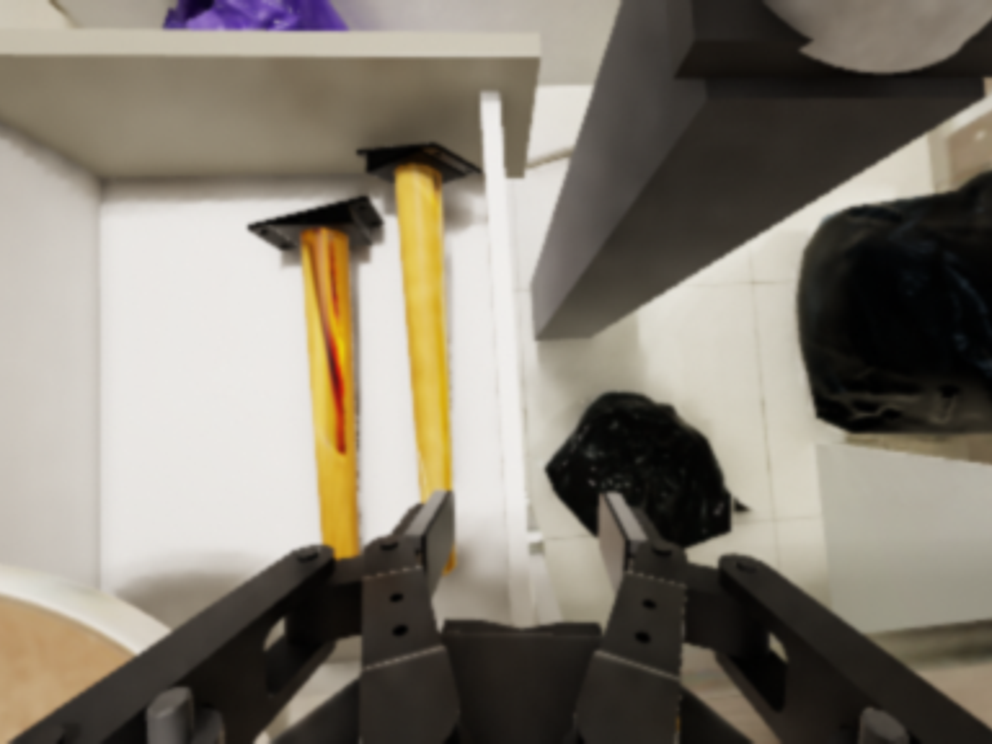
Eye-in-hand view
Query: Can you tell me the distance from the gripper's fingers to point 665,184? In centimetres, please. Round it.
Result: 22
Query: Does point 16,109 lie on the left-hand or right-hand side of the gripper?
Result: left
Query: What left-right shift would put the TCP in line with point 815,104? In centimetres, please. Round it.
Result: 14 right
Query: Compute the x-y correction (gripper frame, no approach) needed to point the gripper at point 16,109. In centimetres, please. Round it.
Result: 32 left / 21 up
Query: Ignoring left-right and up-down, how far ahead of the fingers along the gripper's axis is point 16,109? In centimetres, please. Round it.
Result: 11
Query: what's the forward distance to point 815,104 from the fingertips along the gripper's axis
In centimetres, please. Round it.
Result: 6
